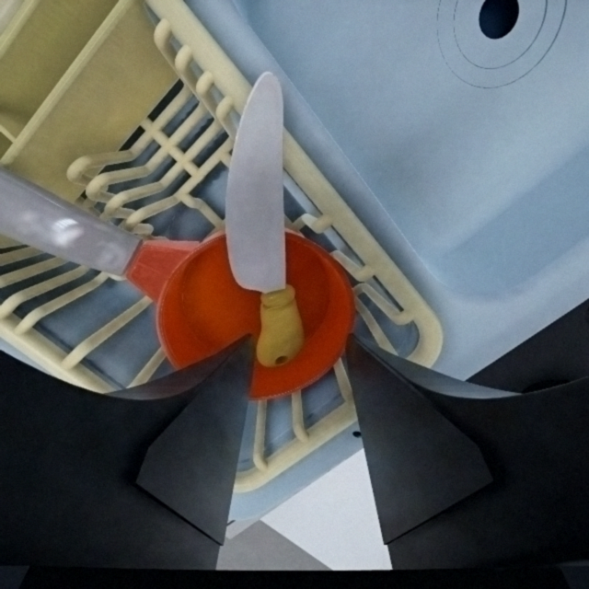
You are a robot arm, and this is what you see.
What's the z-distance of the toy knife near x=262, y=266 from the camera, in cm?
About 12 cm.
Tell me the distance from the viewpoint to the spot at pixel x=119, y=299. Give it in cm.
About 17 cm.
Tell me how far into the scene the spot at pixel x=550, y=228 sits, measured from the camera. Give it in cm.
About 14 cm.
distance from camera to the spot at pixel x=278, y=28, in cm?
About 14 cm.
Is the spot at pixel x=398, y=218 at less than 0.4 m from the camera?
Yes.
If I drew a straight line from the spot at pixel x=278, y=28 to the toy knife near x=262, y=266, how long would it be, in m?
About 0.11 m.
